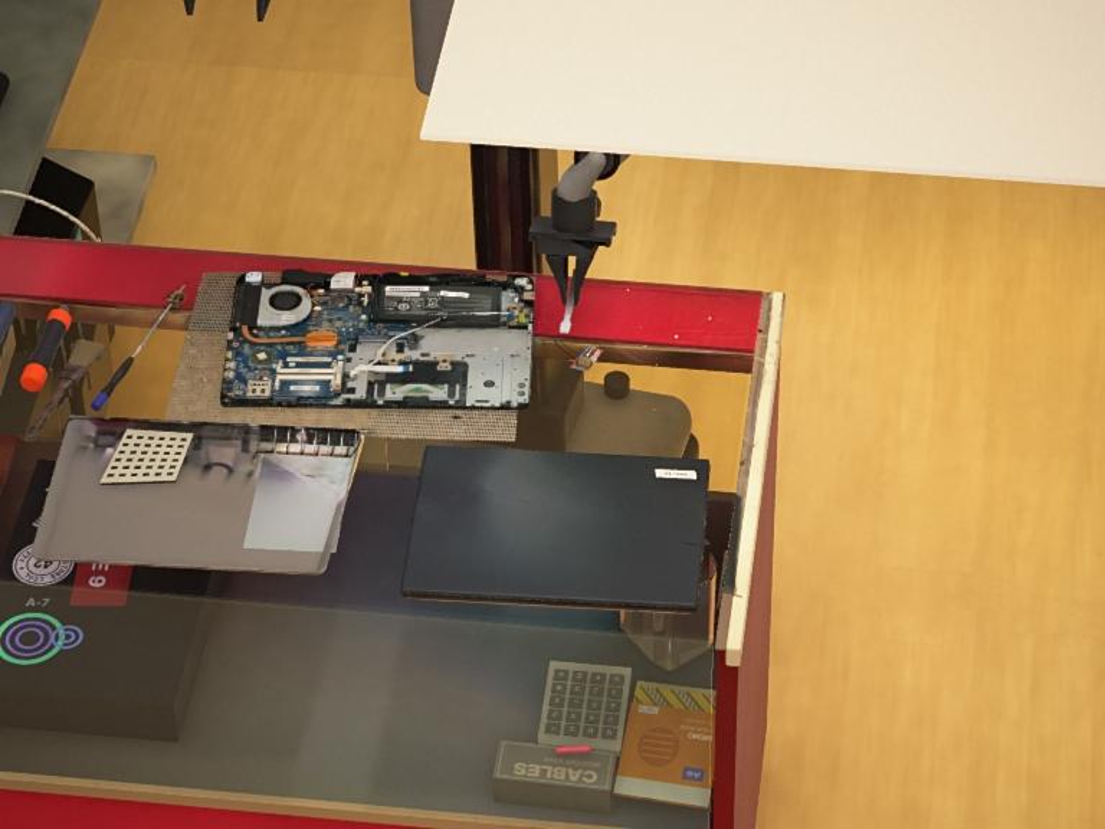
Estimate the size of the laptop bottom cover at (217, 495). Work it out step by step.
Actual size ≈ 36.0 cm
Edge pixels: (49, 487), (345, 502)
Apparent size = √((345 − 49)² + (502 − 487)²) = 296 px
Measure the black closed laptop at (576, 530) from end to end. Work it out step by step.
Actual size ≈ 34.7 cm
Edge pixels: (411, 521), (704, 537)
Apparent size = √((704 − 411)² + (537 − 521)²) = 293 px
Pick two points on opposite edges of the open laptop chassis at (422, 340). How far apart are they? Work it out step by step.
Actual size ≈ 39.0 cm
Edge pixels: (226, 339), (533, 342)
Apparent size = √((533 − 226)² + (342 − 339)²) = 307 px
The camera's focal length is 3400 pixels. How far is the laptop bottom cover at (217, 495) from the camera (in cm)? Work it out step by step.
Distance = focal length × actual size ÷ apparent size = 3400 × 36.0 ÷ 296 = 413.5 cm
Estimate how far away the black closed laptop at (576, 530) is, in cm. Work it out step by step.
Distance = focal length × actual size ÷ apparent size = 3400 × 34.7 ÷ 293 = 402.7 cm
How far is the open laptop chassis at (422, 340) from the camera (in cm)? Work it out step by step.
Distance = focal length × actual size ÷ apparent size = 3400 × 39.0 ÷ 307 = 431.9 cm
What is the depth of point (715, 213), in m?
5.835
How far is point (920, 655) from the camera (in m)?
5.078
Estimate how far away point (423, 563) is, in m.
3.975
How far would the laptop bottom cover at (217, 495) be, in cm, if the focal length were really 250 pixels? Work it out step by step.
Distance = focal length × actual size ÷ apparent size = 250 × 36.0 ÷ 296 = 30.4 cm
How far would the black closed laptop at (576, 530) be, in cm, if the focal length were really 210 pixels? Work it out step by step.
Distance = focal length × actual size ÷ apparent size = 210 × 34.7 ÷ 293 = 24.9 cm
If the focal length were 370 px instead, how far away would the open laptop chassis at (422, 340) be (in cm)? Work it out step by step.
Distance = focal length × actual size ÷ apparent size = 370 × 39.0 ÷ 307 = 47.0 cm
